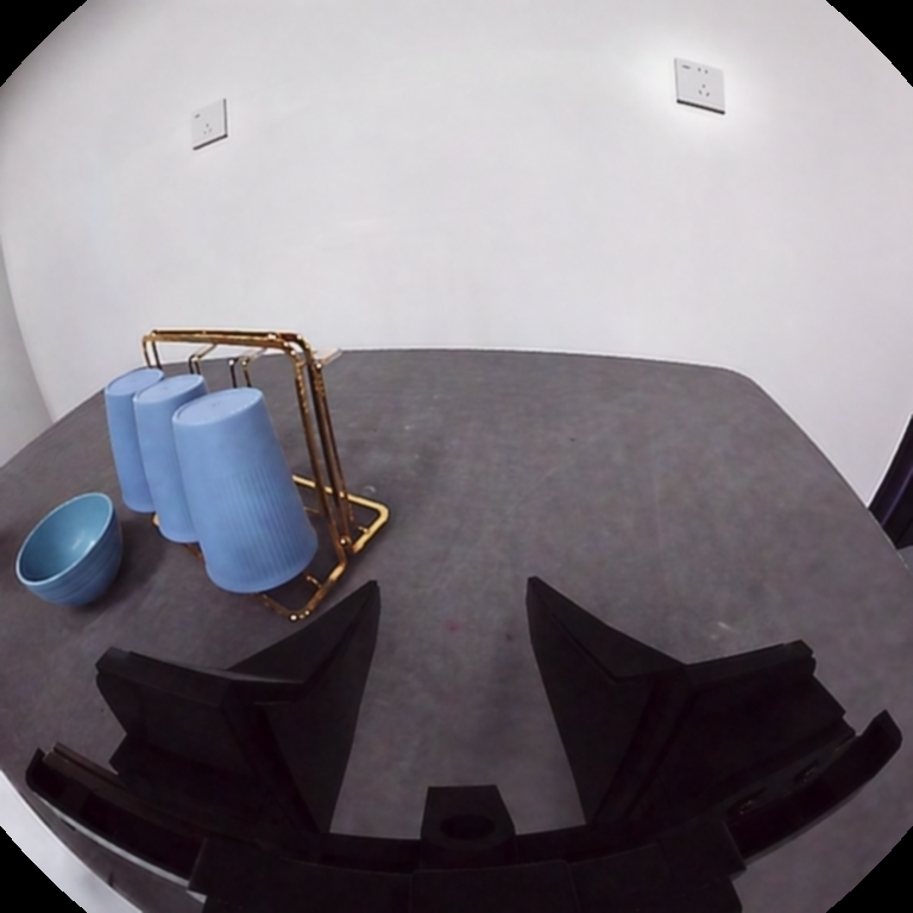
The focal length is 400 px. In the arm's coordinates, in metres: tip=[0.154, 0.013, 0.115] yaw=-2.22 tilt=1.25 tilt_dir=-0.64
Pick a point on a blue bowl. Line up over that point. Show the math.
Blue bowl: at (50, 560)
Going straight down, the gripper lands at: (463, 724)
Offset right in the picture ≈ -0.392 m
Offset up in the picture ≈ 0.075 m
Picture right, in the arm's axes = (cos(yaw), sin(yaw)) = (cos(-2.22), sin(-2.22)) = (-0.605, -0.797)
Picture up, in the arm's axes = (-sin(yaw), cos(yaw)) = (0.797, -0.605)
Move = offset right * picture right + offset up * picture up = -0.392 * (-0.605, -0.797) + 0.075 * (0.797, -0.605) = (0.297, 0.267) m
Goal = tip + move = (0.154, 0.013) + (0.297, 0.267) = (0.451, 0.280) m
Distance to move = sqrt(0.297^2 + 0.267^2) = 0.399 m
Lined up before moving (within 0.02 m)? 0.399 >= 0.02, so no
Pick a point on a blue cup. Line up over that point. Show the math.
Blue cup: at (214, 448)
Going straight down, the gripper lands at: (463, 724)
Offset right in the picture ≈ -0.124 m
Offset up in the picture ≈ 0.083 m
Picture right, in the arm's axes = (cos(yaw), sin(yaw)) = (cos(-2.22), sin(-2.22)) = (-0.605, -0.797)
Picture up, in the arm's axes = (-sin(yaw), cos(yaw)) = (0.797, -0.605)
Move = offset right * picture right + offset up * picture up = -0.124 * (-0.605, -0.797) + 0.083 * (0.797, -0.605) = (0.141, 0.049) m
Goal = tip + move = (0.154, 0.013) + (0.141, 0.049) = (0.295, 0.062) m
Distance to move = sqrt(0.141^2 + 0.049^2) = 0.149 m
Lined up before moving (within 0.02 m)? 0.149 >= 0.02, so no
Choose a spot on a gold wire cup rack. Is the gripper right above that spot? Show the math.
Gold wire cup rack: at (314, 372)
Going straight down, the gripper lands at: (463, 724)
Offset right in the picture ≈ -0.077 m
Offset up in the picture ≈ 0.133 m
Picture right, in the arm's axes = (cos(yaw), sin(yaw)) = (cos(-2.22), sin(-2.22)) = (-0.605, -0.797)
Picture up, in the arm's axes = (-sin(yaw), cos(yaw)) = (0.797, -0.605)
Move = offset right * picture right + offset up * picture up = -0.077 * (-0.605, -0.797) + 0.133 * (0.797, -0.605) = (0.153, -0.019) m
Goal = tip + move = (0.154, 0.013) + (0.153, -0.019) = (0.307, -0.006) m
Distance to move = sqrt(0.153^2 + (-0.019)^2) = 0.154 m
Lined up (within 0.02 m)? 0.154 >= 0.02, so no
